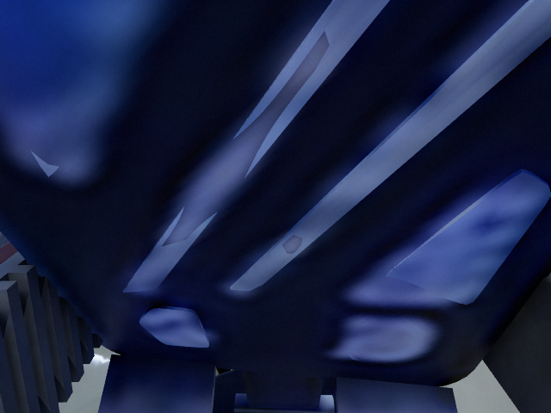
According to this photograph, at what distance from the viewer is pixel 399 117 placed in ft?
0.118

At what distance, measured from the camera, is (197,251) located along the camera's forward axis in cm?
5.0

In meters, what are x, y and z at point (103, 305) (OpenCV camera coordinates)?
(-0.023, 0.013, 0.062)

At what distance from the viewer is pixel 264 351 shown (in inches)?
2.79

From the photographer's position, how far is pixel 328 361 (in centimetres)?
7.1

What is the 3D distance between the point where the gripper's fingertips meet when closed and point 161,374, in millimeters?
26

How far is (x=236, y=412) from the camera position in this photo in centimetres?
11.2

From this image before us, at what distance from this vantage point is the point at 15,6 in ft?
0.088

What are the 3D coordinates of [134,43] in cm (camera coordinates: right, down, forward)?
(-0.9, -1.0, 2.9)

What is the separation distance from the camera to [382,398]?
7.3cm

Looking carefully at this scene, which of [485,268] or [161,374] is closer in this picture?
[485,268]

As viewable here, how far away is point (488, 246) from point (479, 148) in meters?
0.013

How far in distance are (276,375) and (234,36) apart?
8.0 cm

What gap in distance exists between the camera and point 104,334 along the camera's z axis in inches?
2.81

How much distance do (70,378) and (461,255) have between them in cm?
5.1

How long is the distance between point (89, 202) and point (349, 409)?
0.052m

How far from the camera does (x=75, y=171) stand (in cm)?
3.9

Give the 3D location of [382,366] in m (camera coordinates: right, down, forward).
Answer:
(0.016, 0.024, 0.070)

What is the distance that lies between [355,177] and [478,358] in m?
0.041

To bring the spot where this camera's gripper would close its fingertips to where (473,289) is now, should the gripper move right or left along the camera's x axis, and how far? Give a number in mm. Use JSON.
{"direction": "right", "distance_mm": 21}

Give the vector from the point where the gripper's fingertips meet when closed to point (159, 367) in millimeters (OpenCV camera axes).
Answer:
(-20, 16, 6)

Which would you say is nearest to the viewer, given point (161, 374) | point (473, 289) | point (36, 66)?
point (36, 66)

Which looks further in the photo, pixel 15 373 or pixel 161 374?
pixel 161 374

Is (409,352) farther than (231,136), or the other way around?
(409,352)

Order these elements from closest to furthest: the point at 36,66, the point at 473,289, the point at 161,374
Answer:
the point at 36,66 < the point at 473,289 < the point at 161,374
